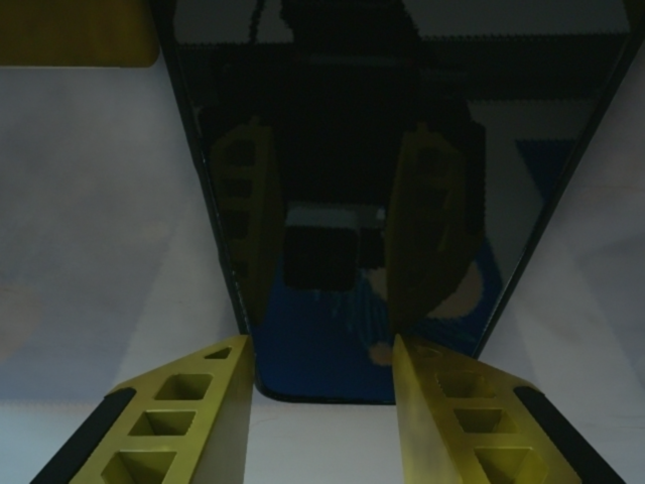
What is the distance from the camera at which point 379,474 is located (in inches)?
10.05

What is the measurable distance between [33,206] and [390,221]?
0.293 feet

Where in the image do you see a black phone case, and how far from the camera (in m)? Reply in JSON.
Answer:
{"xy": [628, 52], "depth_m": 0.062}

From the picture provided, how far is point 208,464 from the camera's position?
0.245 ft

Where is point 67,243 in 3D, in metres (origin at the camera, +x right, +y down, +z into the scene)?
(-0.071, 0.000, 0.113)

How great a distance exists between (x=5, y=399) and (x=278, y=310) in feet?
0.553

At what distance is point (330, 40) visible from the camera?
6.2cm

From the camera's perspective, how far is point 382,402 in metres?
0.154

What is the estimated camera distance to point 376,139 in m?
0.074

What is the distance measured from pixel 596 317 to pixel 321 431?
0.137 meters

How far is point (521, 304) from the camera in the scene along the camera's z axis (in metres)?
0.124

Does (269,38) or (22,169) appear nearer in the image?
(269,38)

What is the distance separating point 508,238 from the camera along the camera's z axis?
0.298 ft

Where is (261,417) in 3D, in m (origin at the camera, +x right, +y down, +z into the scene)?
(-0.030, 0.085, 0.197)

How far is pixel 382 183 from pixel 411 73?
0.073 ft

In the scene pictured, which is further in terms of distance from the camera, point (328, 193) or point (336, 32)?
point (328, 193)

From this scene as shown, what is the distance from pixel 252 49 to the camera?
6.4cm
